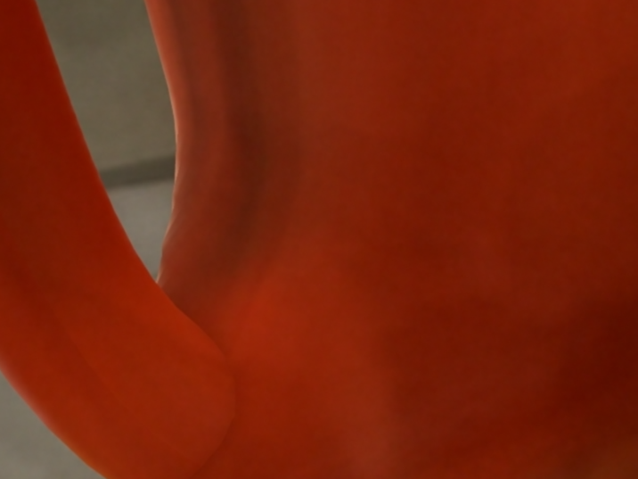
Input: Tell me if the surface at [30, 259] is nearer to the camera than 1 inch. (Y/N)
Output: N
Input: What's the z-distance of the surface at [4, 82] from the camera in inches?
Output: 1.6 inches
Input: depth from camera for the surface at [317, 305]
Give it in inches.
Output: 2.2 inches
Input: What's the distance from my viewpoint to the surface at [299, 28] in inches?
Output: 2.2 inches
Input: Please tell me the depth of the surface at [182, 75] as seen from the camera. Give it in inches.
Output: 3.0 inches
